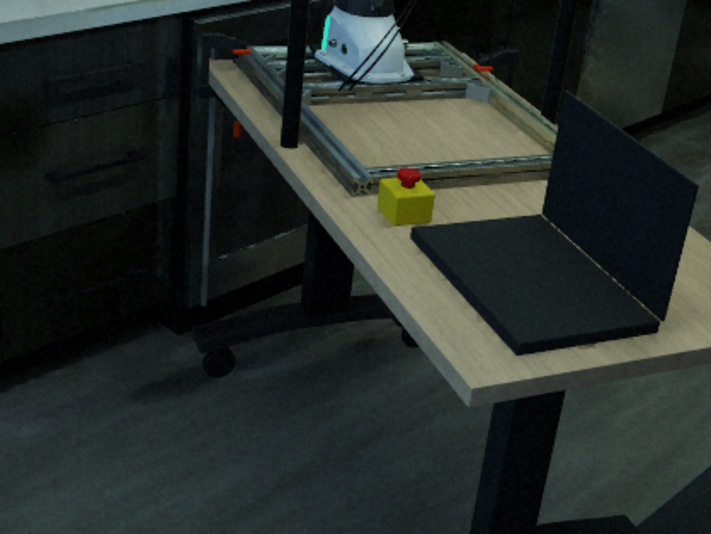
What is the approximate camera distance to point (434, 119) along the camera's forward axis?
2.377 m

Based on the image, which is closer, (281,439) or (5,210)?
(5,210)

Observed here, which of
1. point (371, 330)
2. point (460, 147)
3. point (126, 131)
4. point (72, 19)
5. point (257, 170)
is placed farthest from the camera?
point (371, 330)

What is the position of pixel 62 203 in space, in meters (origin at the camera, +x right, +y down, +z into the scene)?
(-0.608, -0.134, 2.607)

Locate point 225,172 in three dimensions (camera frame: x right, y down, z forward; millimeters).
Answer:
(-299, -219, 2853)

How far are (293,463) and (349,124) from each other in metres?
0.767

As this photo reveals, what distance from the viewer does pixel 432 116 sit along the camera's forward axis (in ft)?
7.848

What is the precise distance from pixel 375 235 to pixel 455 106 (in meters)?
0.626

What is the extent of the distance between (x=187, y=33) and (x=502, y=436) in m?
1.150

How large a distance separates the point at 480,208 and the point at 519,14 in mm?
1618

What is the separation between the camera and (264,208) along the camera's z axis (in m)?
3.003

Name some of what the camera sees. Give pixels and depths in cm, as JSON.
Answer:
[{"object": "drawer", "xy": [108, 157], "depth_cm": 264.3}]

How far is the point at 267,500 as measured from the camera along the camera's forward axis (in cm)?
251.5

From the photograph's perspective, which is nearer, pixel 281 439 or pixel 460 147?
pixel 460 147

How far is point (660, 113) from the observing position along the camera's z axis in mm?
4401

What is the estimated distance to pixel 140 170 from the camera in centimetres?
272.3

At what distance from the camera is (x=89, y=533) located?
7.854 feet

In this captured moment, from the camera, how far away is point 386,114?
237.4 centimetres
